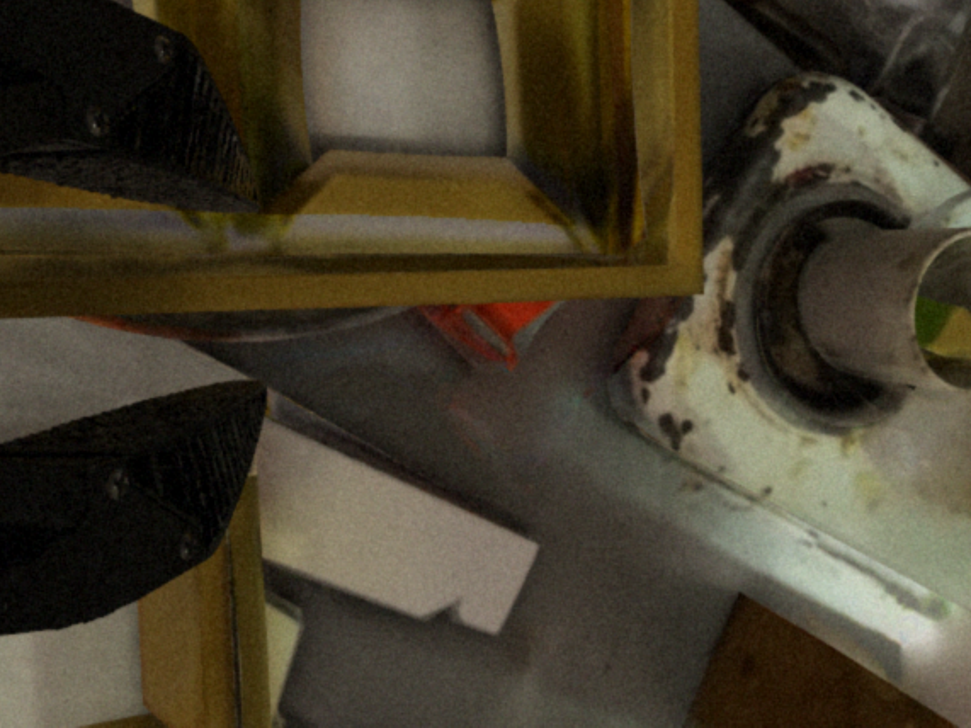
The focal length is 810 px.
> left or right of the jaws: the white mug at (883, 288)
right
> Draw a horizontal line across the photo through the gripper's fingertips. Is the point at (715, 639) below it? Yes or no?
yes
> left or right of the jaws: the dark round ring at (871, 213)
right
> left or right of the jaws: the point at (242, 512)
left
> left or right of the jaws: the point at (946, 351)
right
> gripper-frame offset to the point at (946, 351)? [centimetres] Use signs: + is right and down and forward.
24.6, 3.1, 22.8
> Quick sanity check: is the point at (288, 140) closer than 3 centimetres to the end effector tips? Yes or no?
no
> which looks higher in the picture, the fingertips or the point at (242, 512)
the fingertips
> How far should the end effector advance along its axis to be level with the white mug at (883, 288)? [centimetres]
20.8
